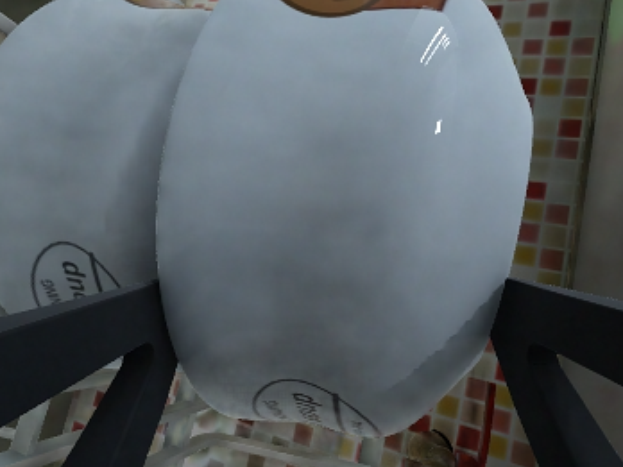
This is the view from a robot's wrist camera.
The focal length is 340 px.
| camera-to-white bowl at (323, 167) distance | 6 centimetres. |
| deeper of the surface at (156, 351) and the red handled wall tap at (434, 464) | The red handled wall tap at (434, 464). |
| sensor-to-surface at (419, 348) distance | 6 centimetres. |
